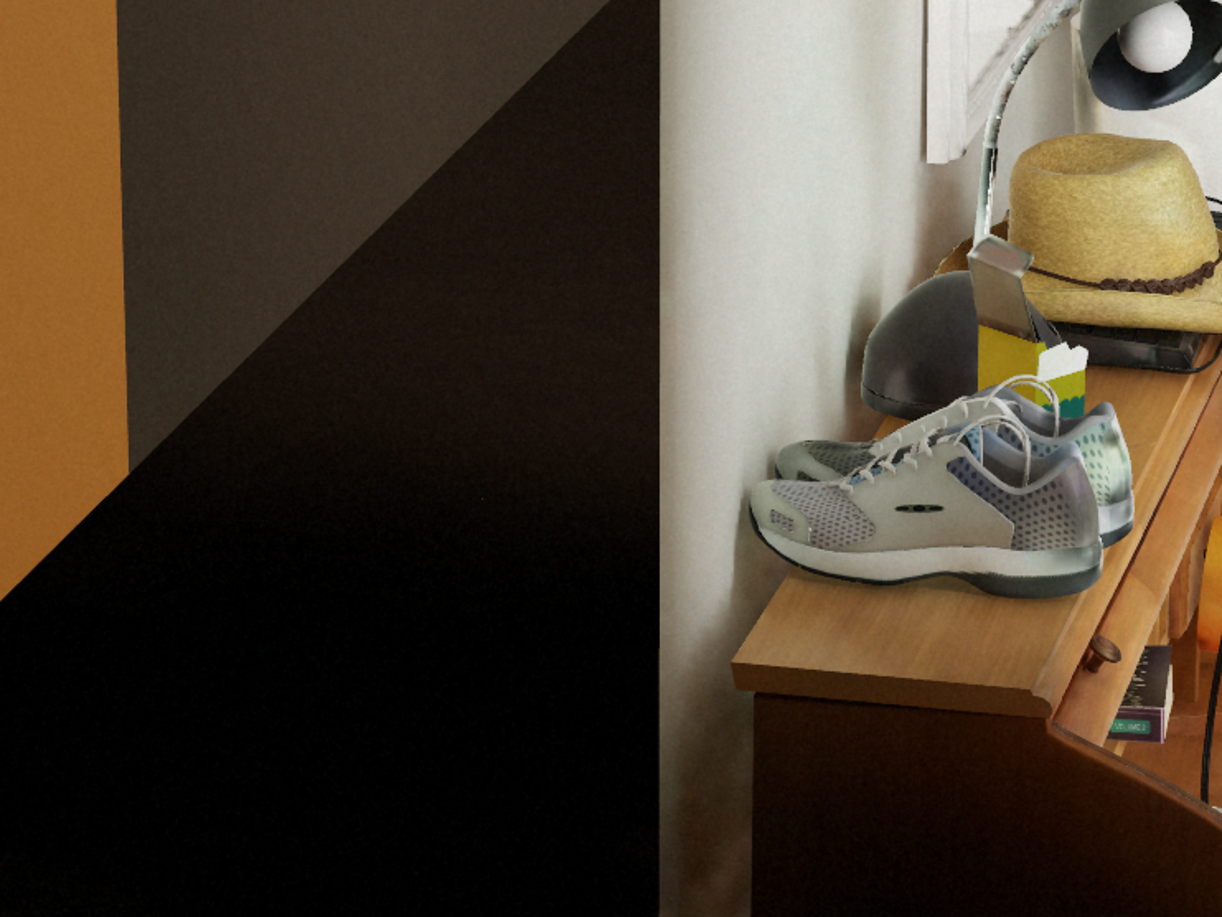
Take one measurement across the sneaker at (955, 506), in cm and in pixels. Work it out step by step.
Real size: about 26.0 cm
Endpoints: (749, 506), (1098, 506)
Size in pixels = 1098 - 749 = 349 px
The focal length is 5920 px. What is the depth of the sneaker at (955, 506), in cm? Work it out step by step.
Depth = focal length * real size / size in pixels = 5920 * 26.0 / 349 = 441.0 cm
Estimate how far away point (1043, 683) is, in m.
4.105
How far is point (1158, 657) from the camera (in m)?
4.828
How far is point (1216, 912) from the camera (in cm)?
411.4
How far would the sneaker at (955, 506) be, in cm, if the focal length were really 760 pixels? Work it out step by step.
Depth = focal length * real size / size in pixels = 760 * 26.0 / 349 = 56.6 cm
